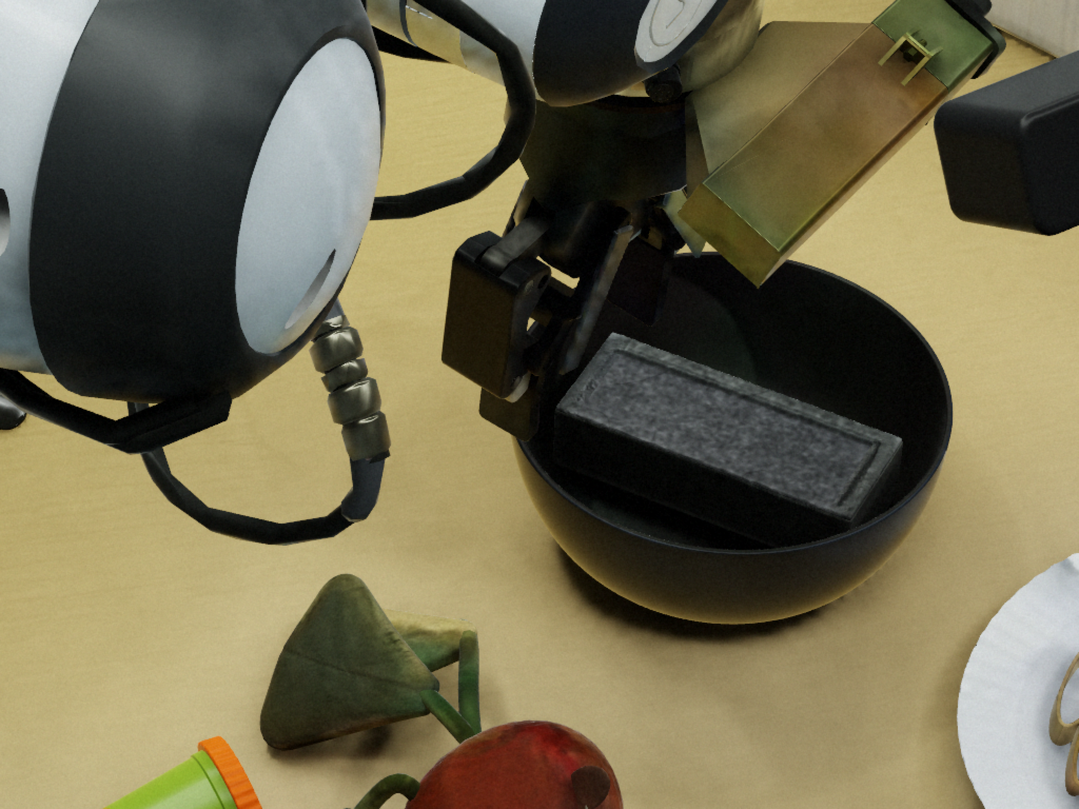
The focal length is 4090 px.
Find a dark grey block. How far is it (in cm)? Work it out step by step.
Location: (630, 441)
Endpoints: (700, 520), (751, 383)
Size in pixels = √((751 - 700)² + (520 - 383)²) = 146 px
Physical size ≈ 5.7 cm
Depth = focal length · physical size / size in pixels = 4090 · 5.7 / 146 = 159.7 cm
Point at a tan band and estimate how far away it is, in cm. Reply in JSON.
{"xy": [1064, 732], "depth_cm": 151.1}
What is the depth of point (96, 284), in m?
0.818
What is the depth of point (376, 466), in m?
1.018
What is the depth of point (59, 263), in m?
0.817
